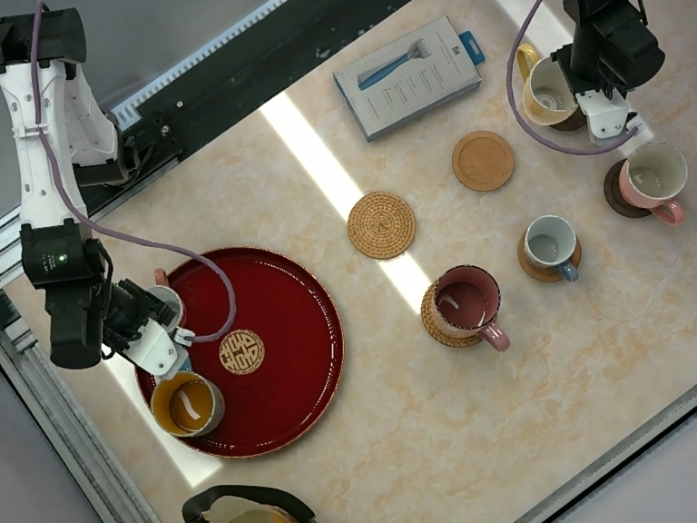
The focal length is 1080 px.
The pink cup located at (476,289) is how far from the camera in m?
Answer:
1.55
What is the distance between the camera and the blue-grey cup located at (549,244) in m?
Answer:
1.56
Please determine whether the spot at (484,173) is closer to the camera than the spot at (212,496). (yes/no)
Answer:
no
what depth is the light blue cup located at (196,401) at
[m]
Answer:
1.53
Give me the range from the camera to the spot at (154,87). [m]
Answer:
1.63
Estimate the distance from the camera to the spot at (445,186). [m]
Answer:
1.59
